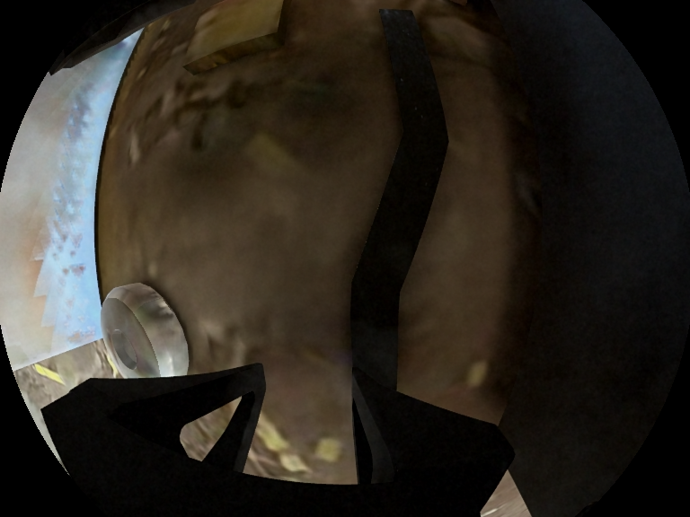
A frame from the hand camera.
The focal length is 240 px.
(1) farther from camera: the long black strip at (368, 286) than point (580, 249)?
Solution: yes
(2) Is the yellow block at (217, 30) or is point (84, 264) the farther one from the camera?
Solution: point (84, 264)
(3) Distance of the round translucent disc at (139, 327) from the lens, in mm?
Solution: 96
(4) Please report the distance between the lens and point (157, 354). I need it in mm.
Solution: 99
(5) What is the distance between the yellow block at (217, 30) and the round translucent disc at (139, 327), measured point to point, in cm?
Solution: 18.4
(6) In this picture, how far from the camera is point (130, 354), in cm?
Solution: 10.7
